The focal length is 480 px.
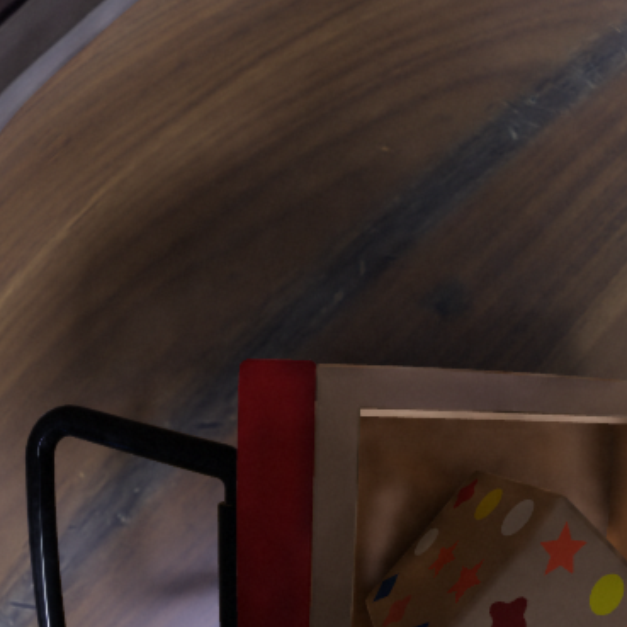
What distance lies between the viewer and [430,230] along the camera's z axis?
0.18 metres

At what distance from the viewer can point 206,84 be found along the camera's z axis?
0.621 feet

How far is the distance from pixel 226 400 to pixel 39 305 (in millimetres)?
85

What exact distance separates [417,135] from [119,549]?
0.646 feet

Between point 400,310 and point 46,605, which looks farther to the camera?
point 400,310

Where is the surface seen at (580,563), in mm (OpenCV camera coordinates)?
(58, 49, 81)

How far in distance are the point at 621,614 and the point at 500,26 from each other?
0.24 metres

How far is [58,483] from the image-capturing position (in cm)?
15.5

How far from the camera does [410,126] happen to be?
0.19 metres

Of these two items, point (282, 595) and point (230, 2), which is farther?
point (230, 2)

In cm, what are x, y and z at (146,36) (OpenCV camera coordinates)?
(-7.5, -13.5, 19.6)

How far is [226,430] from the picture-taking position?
0.16 meters

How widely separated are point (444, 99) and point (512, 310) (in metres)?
0.09

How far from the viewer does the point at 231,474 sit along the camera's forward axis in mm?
94

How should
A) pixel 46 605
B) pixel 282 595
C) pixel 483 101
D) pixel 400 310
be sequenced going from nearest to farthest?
1. pixel 282 595
2. pixel 46 605
3. pixel 400 310
4. pixel 483 101

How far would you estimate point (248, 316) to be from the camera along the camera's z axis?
0.17 m

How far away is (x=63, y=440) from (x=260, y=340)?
83 millimetres

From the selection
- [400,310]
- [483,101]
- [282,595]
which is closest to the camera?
[282,595]

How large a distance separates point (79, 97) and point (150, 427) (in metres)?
0.17

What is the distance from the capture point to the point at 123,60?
193mm

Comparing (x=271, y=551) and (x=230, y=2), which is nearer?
(x=271, y=551)

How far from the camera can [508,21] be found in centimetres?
20.3

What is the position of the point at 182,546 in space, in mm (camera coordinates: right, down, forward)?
(-47, 81, 152)
